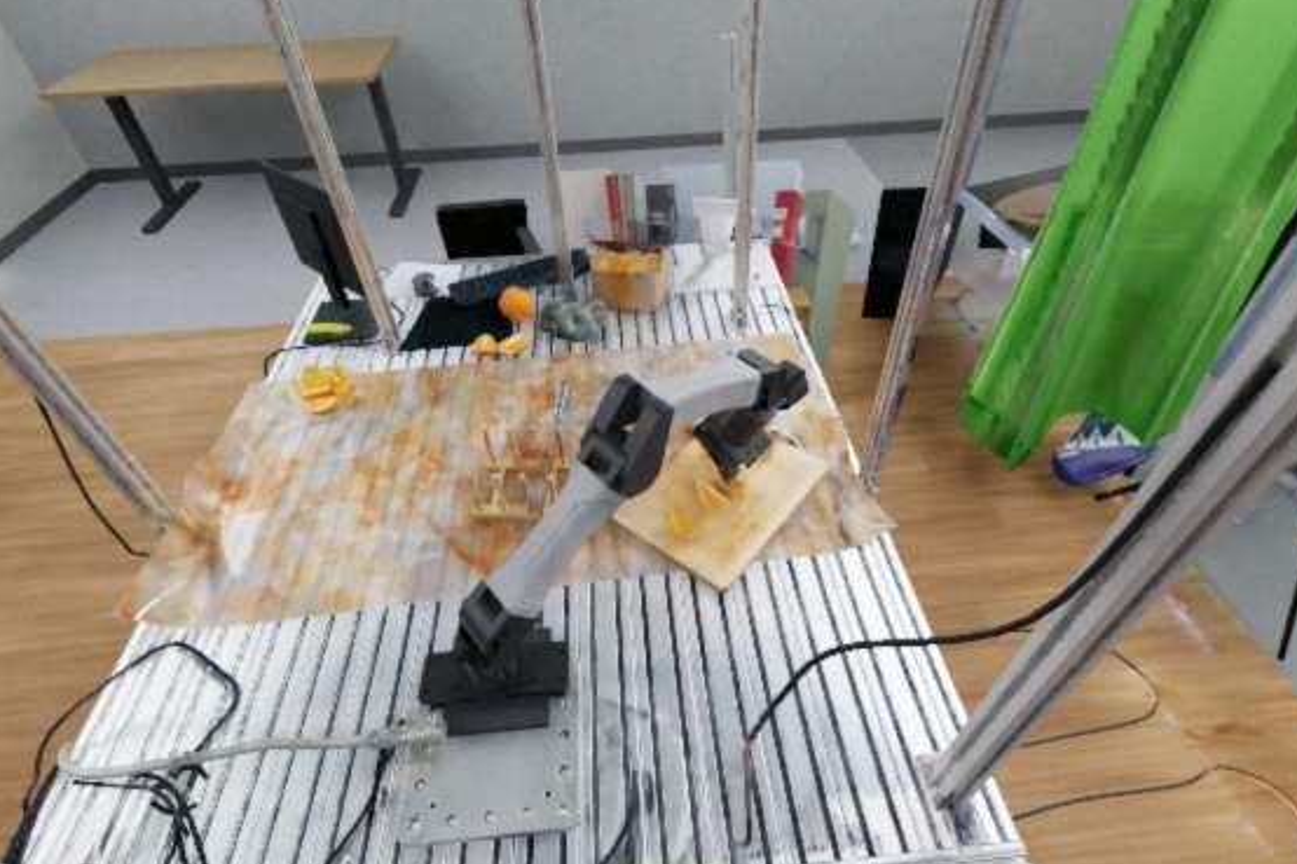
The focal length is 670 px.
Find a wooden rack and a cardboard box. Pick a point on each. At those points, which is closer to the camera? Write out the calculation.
Wooden rack: at (504, 511), depth ≈ 116.2 cm
Cardboard box: at (635, 279), depth ≈ 157.2 cm
Depths: 116.2 < 157.2
Closer to the camera: wooden rack
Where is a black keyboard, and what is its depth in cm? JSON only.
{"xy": [527, 279], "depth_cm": 170.3}
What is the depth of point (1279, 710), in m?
1.630
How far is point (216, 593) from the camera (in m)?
1.072
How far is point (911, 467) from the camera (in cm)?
224.0
